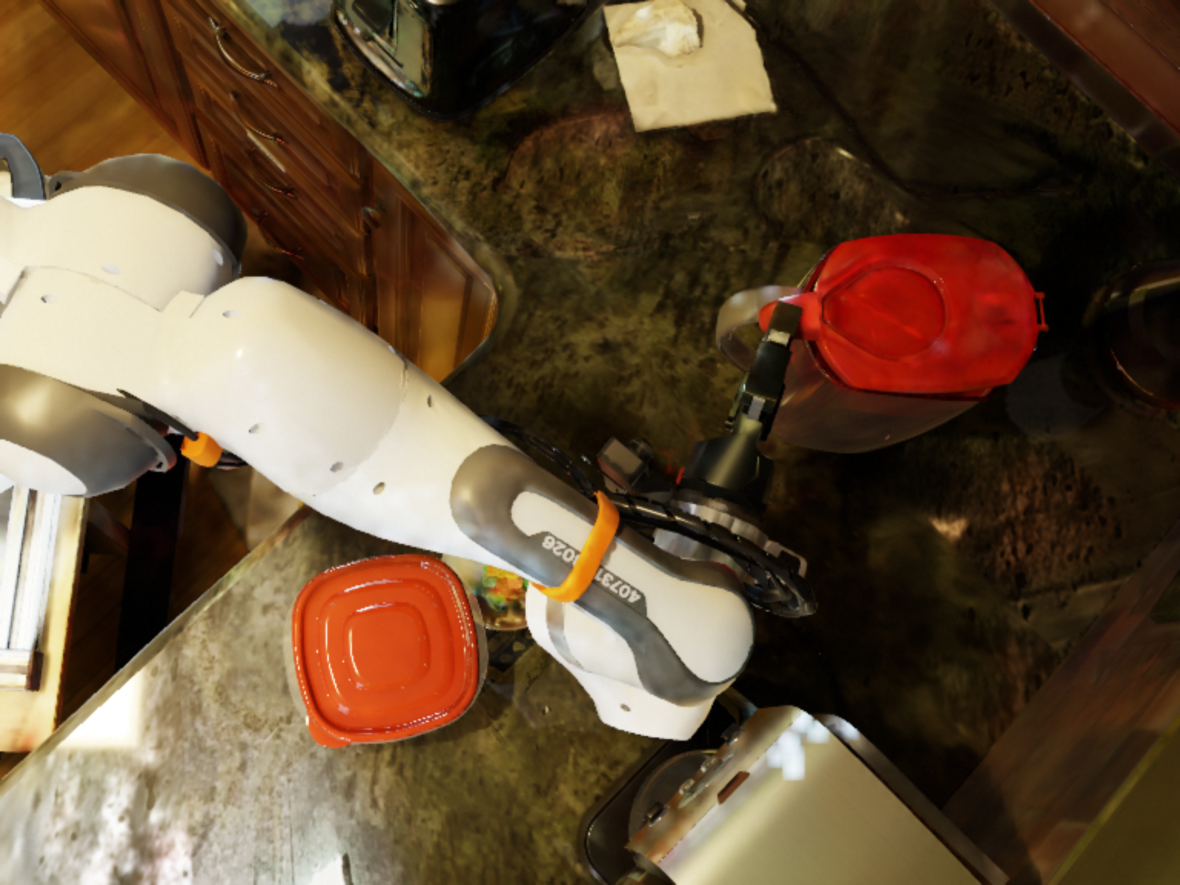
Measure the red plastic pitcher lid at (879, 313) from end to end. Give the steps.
Actual size ≈ 23.4 cm
Endpoints: (759, 313), (1043, 313)
Size in pixels = 1043 - 759 = 284 px
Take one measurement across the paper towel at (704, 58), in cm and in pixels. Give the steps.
Actual size ≈ 15.6 cm
Endpoints: (620, 73), (757, 50)
Size in pixels = sqrt((757 - 620)^2 + (73 - 50)^2) = 139 px
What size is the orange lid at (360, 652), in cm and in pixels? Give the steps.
Actual size ≈ 15.9 cm
Endpoints: (295, 666), (476, 629)
Size in pixels = sqrt((476 - 295)^2 + (666 - 629)^2) = 185 px
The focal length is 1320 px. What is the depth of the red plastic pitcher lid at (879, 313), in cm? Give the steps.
Distance = focal length * actual size / size in pixels = 1320 * 23.4 / 284 = 108.8 cm
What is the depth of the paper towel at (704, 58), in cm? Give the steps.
Distance = focal length * actual size / size in pixels = 1320 * 15.6 / 139 = 148.1 cm
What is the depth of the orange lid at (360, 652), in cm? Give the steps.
Distance = focal length * actual size / size in pixels = 1320 * 15.9 / 185 = 113.4 cm
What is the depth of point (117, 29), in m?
1.90
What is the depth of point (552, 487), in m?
0.81
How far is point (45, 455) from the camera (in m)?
0.73
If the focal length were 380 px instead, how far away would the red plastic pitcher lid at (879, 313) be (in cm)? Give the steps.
Distance = focal length * actual size / size in pixels = 380 * 23.4 / 284 = 31.3 cm
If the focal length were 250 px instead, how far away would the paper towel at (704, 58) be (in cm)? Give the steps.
Distance = focal length * actual size / size in pixels = 250 * 15.6 / 139 = 28.1 cm
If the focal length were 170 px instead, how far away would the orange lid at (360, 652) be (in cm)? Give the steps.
Distance = focal length * actual size / size in pixels = 170 * 15.9 / 185 = 14.6 cm
